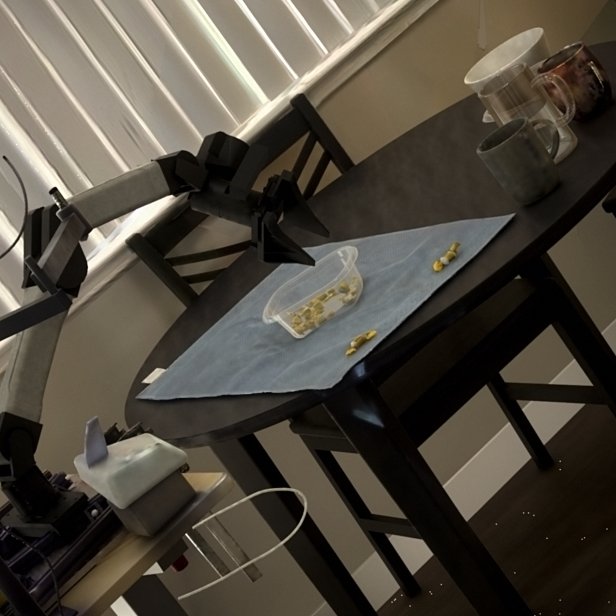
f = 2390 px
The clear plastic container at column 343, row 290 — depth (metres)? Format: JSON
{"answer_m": 3.63}

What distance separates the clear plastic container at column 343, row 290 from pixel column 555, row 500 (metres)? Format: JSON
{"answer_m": 1.09}

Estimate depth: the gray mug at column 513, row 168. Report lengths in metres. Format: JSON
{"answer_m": 3.52}

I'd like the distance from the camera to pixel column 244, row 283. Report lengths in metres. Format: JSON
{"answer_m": 4.18}

